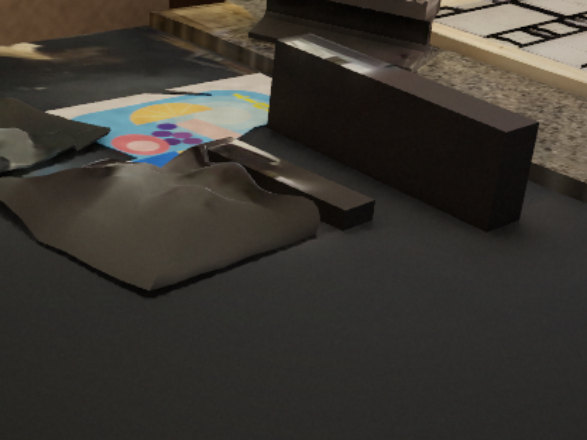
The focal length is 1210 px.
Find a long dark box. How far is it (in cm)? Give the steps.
Pixel: (415, 143)
Endpoints: (377, 180), (418, 74)
Apparent span = sqrt((418 - 377)^2 + (180 - 74)^2) = 114 px
Actual span ≈ 12.0 cm
Depth = focal length * actual span / apparent span = 1210 * 12.0 / 114 = 127.4 cm
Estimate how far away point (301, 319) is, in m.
1.005
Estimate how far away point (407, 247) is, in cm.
114.9
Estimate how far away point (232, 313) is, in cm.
100.4
